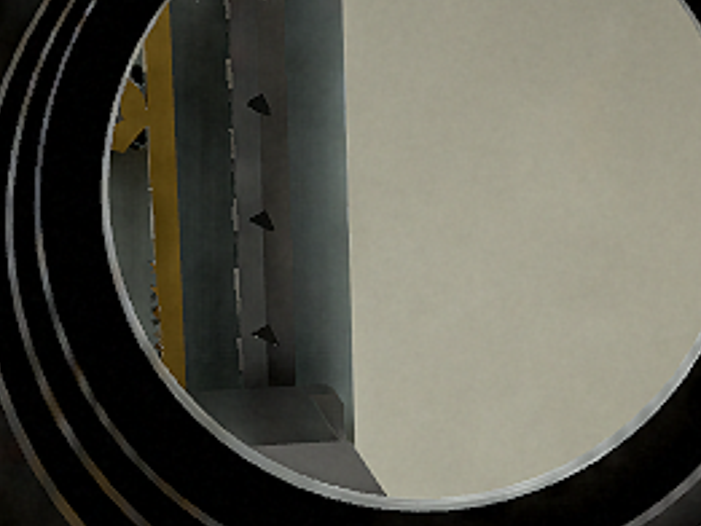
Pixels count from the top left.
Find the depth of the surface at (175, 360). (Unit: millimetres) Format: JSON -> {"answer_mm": 268}
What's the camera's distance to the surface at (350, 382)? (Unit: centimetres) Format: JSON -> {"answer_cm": 27.9}
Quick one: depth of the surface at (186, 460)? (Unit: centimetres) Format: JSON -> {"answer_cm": 10.1}
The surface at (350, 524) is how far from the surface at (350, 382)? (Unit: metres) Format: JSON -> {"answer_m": 0.177}
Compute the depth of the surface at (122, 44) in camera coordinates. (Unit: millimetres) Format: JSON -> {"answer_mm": 99}
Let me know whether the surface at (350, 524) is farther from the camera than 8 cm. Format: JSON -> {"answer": true}
